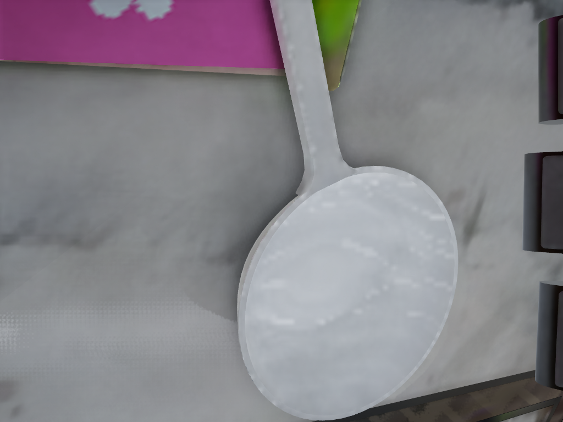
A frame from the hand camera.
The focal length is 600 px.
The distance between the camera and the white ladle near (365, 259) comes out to 297mm.
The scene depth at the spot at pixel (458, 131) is 303mm.
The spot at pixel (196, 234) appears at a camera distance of 246mm.
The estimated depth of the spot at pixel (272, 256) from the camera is 267mm.
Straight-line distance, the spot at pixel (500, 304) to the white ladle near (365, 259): 146mm.
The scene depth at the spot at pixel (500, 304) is 394mm.
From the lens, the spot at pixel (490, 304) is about 388mm away.
